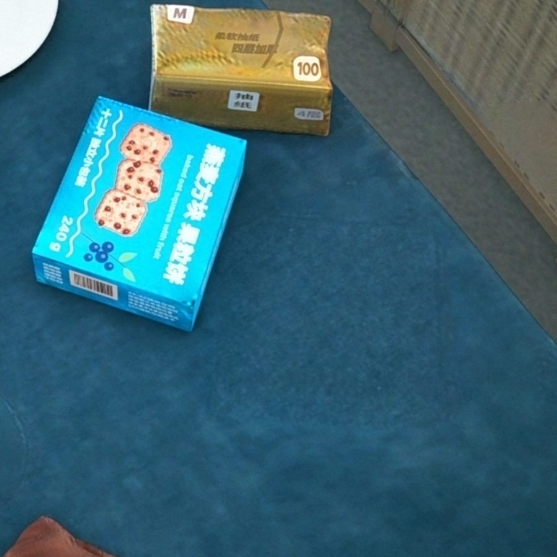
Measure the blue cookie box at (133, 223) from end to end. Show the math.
True size ≈ 16.8 cm
Edge pixels: (107, 304), (168, 116)
Size in pixels = √((168 - 107)² + (304 - 116)²) = 198 px
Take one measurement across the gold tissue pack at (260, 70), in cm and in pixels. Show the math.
True size ≈ 15.0 cm
Edge pixels: (151, 64), (328, 74)
Size in pixels = √((328 - 151)² + (74 - 64)²) = 177 px
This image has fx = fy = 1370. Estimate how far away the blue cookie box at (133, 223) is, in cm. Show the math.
Distance from the camera = focal length × true size / size in pixels = 1370 × 16.8 / 198 = 116.2 cm
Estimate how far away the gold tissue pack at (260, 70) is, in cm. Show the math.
Distance from the camera = focal length × true size / size in pixels = 1370 × 15.0 / 177 = 116.1 cm
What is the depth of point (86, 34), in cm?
125.1
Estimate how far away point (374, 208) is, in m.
1.18
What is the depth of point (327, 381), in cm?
110.7
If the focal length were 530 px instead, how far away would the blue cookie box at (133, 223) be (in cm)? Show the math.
Distance from the camera = focal length × true size / size in pixels = 530 × 16.8 / 198 = 45.0 cm
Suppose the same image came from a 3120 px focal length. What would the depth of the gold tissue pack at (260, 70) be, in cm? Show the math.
Distance from the camera = focal length × true size / size in pixels = 3120 × 15.0 / 177 = 264.4 cm
